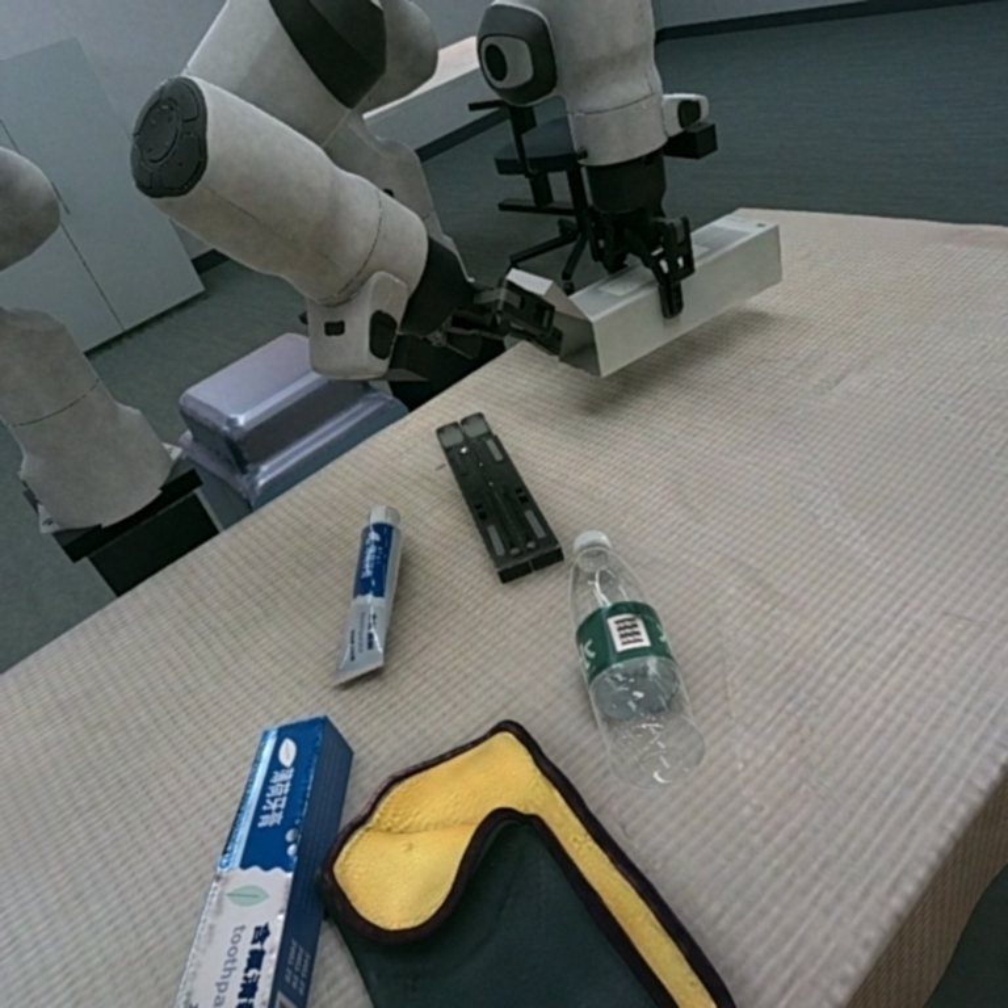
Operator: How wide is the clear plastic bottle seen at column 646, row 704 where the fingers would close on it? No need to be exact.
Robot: About 6 cm.
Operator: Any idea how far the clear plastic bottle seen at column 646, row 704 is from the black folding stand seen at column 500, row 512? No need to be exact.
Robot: Close to 31 cm.
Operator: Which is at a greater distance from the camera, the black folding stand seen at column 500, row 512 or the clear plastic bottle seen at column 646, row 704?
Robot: I'd go with the black folding stand.
